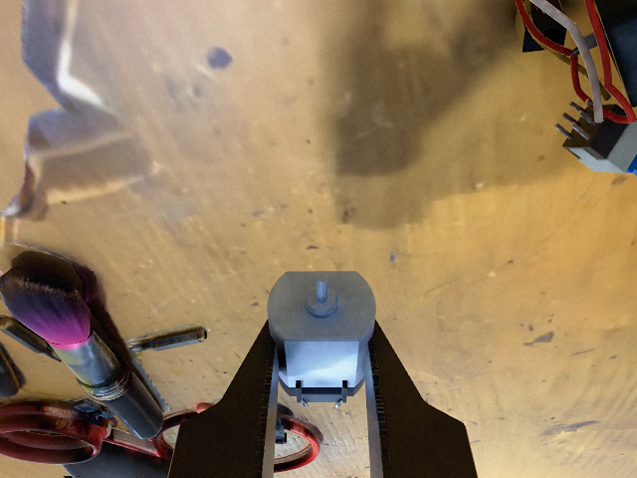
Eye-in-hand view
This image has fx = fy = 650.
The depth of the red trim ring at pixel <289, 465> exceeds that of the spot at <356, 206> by 0.150 m.
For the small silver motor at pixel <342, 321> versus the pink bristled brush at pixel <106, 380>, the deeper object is the pink bristled brush.
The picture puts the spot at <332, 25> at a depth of 0.114 m.
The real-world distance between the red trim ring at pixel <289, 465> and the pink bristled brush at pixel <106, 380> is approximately 0.128 m.
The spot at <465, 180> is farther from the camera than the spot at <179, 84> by 0.023 m.
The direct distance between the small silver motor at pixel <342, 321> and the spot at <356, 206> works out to 0.045 m.
